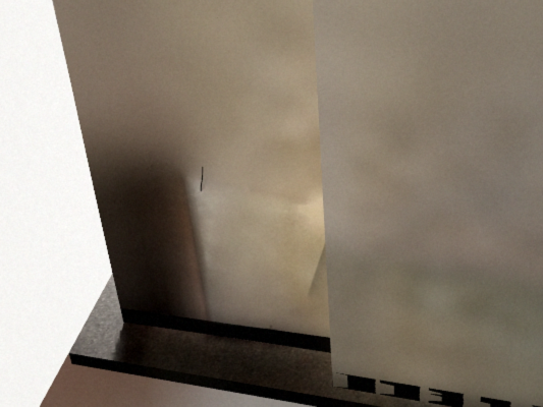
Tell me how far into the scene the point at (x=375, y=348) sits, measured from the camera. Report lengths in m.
From the viewpoint of this photo, the point at (x=375, y=348) is 3.56 m away.
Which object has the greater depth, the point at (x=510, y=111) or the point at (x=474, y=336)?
Seen from the camera, of the point at (x=510, y=111) and the point at (x=474, y=336) the further one is the point at (x=474, y=336).
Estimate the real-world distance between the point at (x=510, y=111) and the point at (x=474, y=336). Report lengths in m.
The point at (x=474, y=336) lies at a distance from the point at (x=510, y=111) of about 0.86 m.
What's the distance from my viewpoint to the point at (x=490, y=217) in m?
The distance from the camera to the point at (x=490, y=217) comes out to 3.08 m.
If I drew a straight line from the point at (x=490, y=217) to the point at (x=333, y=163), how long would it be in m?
A straight line from the point at (x=490, y=217) to the point at (x=333, y=163) would be 0.46 m long.
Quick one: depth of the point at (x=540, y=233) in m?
Along the camera's viewing axis, the point at (x=540, y=233) is 3.07 m out.
